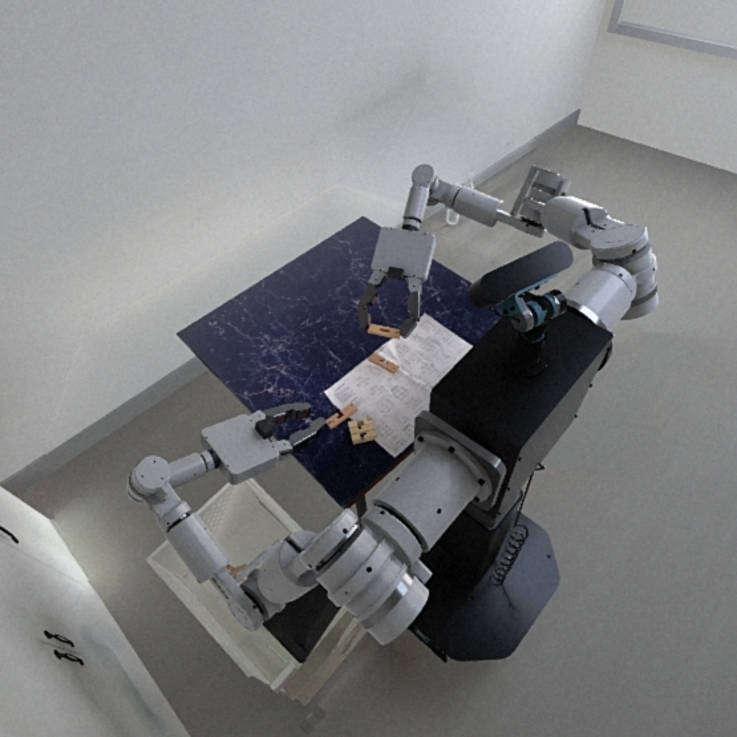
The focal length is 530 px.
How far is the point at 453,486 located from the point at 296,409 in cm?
61.4

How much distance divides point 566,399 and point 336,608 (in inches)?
35.68

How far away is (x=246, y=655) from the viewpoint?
1357 mm

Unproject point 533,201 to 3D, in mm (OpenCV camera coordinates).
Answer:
(416, -423, 1366)

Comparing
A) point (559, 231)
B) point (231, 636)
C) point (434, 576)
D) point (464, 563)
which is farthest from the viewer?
point (434, 576)

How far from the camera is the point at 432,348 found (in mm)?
1566

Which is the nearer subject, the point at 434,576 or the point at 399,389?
the point at 399,389

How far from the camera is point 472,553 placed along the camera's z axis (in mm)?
1394

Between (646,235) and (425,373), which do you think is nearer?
(646,235)

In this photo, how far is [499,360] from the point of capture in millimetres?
873

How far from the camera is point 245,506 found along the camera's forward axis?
156.2 cm

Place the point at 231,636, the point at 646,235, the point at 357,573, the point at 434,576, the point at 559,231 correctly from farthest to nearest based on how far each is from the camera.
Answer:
1. the point at 434,576
2. the point at 231,636
3. the point at 559,231
4. the point at 646,235
5. the point at 357,573

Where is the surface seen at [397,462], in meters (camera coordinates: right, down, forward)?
(0.075, 0.244, 1.355)

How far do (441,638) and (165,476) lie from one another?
1039mm

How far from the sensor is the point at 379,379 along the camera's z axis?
59.37 inches

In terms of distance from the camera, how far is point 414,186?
4.789 ft

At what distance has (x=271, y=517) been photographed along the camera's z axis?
1592mm

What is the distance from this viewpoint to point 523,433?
0.787 m

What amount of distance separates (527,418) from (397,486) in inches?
8.74

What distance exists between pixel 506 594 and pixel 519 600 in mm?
43

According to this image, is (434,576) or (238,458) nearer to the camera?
(238,458)

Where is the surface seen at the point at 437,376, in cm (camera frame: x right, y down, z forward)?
(19.6, 2.3, 150.2)

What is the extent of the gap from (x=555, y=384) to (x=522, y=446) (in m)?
0.130
